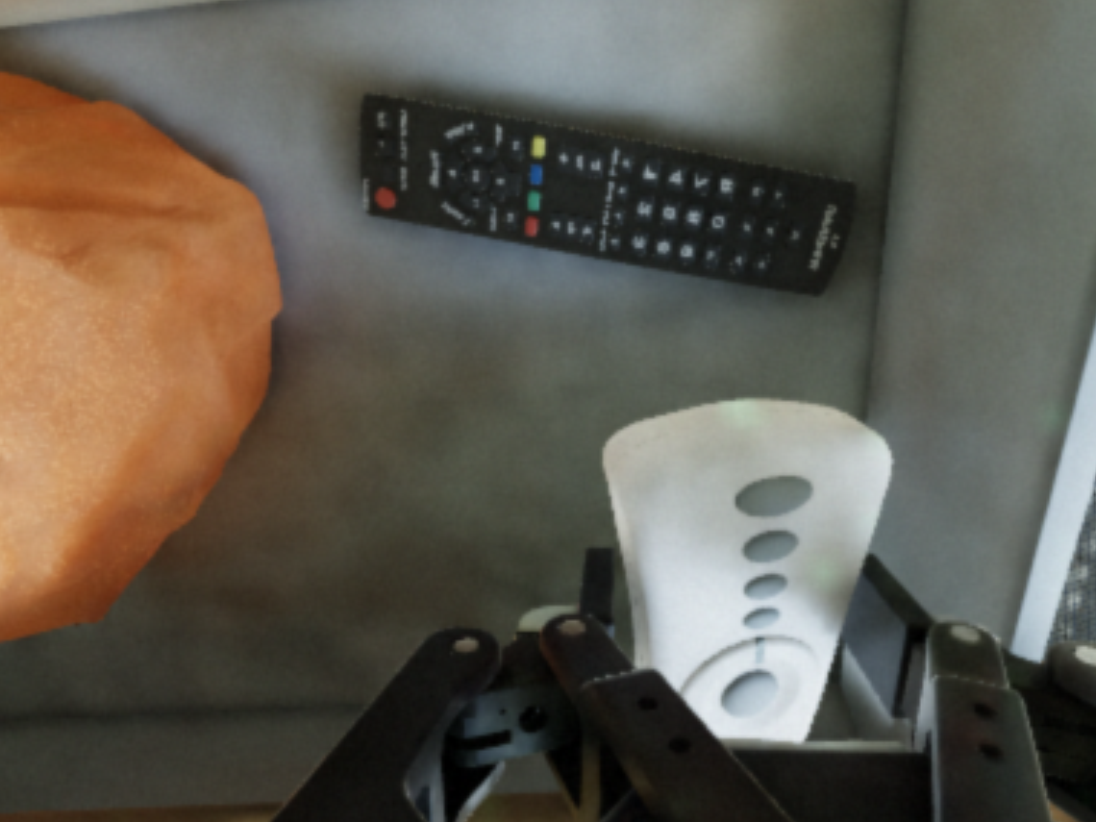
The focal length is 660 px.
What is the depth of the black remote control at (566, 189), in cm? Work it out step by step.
Real span ≈ 21.0 cm
Edge pixels: (357, 150), (847, 242)
Apparent span = √((847 - 357)² + (242 - 150)²) = 499 px
Depth = focal length × real span / apparent span = 660 × 21.0 / 499 = 27.8 cm
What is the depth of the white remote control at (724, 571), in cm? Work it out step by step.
Real span ≈ 5.2 cm
Edge pixels: (625, 571), (859, 571)
Apparent span = 859 - 625 = 234 px
Depth = focal length × real span / apparent span = 660 × 5.2 / 234 = 14.7 cm
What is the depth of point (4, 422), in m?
0.192
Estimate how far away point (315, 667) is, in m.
0.448
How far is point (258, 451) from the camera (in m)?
0.368
